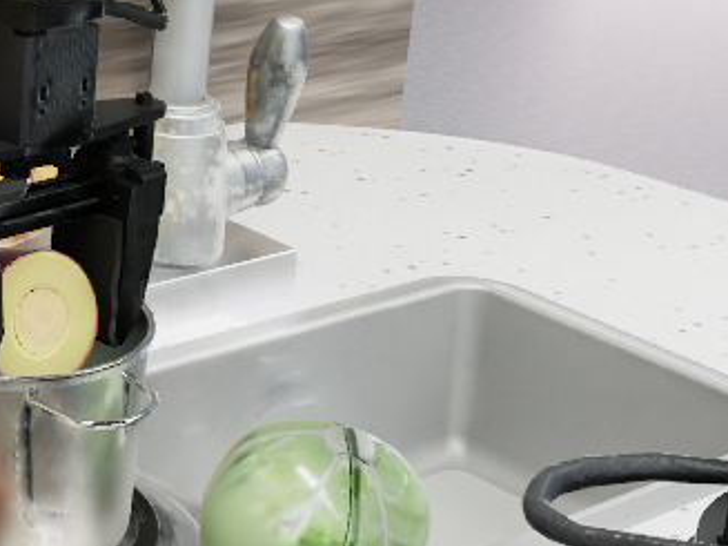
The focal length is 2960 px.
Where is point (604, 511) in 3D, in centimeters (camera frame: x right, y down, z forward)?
(7.6, 7.5, 94.1)

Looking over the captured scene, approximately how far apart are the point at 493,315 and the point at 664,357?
0.08 meters

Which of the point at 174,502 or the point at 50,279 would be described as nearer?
the point at 50,279

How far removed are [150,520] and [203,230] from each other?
0.699 ft

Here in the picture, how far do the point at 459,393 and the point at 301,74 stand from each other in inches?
5.56

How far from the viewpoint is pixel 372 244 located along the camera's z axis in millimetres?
1156

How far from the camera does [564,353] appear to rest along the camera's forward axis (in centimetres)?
109.6

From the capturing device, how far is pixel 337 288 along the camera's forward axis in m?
1.11

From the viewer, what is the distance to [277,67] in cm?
107.0

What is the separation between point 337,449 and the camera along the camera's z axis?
817 millimetres

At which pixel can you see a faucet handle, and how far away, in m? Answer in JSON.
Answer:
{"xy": [263, 119], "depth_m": 1.081}

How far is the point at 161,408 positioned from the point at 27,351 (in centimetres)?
20.4

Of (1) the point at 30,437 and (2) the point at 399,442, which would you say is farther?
(2) the point at 399,442

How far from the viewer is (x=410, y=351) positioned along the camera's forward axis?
110.4 centimetres

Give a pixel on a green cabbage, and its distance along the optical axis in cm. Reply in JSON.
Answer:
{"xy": [294, 480], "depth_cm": 81.0}

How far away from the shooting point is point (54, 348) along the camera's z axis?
820mm

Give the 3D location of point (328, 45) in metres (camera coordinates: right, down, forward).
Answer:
(-0.016, -0.100, 1.308)

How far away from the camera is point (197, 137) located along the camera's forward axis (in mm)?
1042

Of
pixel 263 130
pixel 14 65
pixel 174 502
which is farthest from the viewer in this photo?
pixel 263 130
